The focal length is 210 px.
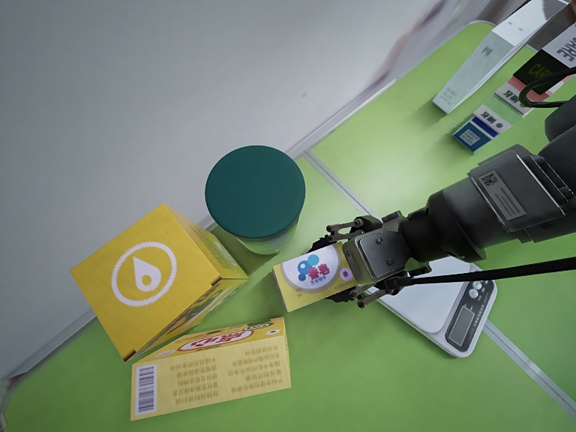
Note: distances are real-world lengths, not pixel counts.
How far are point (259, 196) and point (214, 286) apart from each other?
9.4 cm

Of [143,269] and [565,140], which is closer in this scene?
[565,140]

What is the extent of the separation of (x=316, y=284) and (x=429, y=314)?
6.96 inches

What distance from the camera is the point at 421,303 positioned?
30.8cm

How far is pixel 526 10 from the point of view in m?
0.337

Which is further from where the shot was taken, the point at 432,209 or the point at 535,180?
the point at 432,209

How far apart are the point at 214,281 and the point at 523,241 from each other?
24.7 centimetres

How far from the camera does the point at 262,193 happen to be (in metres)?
0.220

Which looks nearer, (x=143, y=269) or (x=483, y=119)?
(x=143, y=269)

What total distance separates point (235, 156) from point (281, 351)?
20.7cm

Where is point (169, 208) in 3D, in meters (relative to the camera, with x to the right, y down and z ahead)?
(-0.117, -0.008, 0.211)

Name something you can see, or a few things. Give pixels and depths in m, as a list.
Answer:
- green canister (274, 187): 0.222 m
- yellow snack box (224, 368): 0.210 m
- light green box (493, 109): 0.364 m

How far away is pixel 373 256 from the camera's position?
7.21 inches

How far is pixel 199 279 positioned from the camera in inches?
7.40

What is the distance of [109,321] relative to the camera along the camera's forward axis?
0.177 m

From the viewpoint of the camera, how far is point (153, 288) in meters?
0.185

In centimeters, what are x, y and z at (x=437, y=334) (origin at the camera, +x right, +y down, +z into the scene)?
(21.3, 17.0, 30.6)

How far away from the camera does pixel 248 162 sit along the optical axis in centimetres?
23.0
